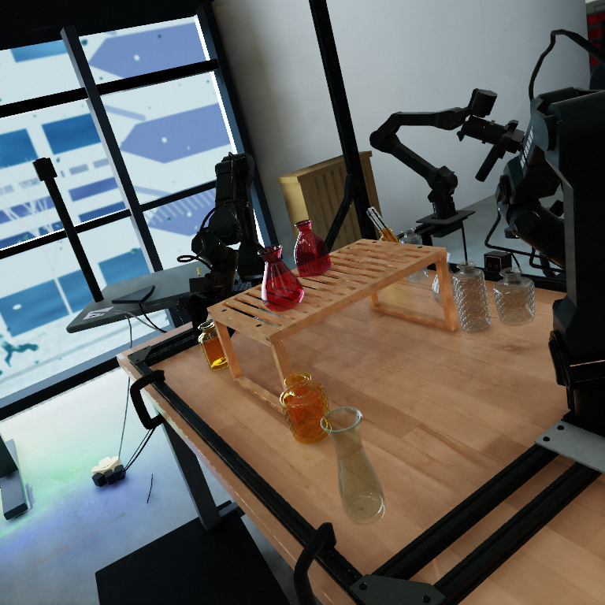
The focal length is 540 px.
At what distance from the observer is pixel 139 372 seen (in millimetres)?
1245

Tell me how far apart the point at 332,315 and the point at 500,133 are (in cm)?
75.1

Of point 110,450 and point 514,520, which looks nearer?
point 514,520

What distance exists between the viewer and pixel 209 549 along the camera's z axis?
1.49 metres

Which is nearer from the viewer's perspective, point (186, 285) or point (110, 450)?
point (186, 285)

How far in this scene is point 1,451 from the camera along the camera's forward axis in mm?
2388

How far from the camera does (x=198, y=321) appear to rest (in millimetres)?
1196

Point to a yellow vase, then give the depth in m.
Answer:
(305,413), 0.798 m

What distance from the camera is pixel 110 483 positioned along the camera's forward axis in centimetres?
219.8

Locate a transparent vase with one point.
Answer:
(343,430)

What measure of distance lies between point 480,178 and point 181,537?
1.39m

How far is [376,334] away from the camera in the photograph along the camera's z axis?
112.6cm

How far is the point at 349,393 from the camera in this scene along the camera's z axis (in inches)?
36.88

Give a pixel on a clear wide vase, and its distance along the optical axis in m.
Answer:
(520, 302), 0.976 m

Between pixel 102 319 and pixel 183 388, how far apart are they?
872 mm

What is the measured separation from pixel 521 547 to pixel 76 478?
2.18 m

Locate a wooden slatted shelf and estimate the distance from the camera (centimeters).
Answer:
(254,326), 88.1 centimeters

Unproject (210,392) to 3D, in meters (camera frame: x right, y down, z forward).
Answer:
(-0.184, 0.181, 1.074)

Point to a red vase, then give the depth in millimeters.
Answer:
[279,276], 884 millimeters

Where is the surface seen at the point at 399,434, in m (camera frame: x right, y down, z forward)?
(0.143, 0.196, 0.795)

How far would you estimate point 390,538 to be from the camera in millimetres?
621

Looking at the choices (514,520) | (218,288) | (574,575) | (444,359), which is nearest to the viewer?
(574,575)
